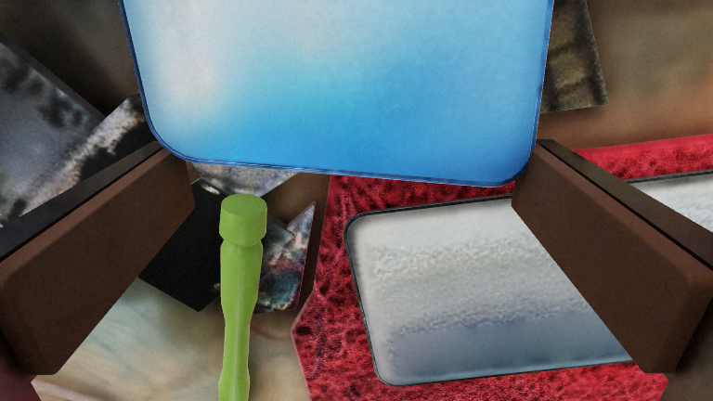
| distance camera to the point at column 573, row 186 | 2.4 inches |
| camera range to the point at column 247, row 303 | 4.9 inches |
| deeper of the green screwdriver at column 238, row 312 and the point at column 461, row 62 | The green screwdriver at column 238, row 312 |
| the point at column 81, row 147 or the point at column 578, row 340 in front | The point at column 81, row 147 |
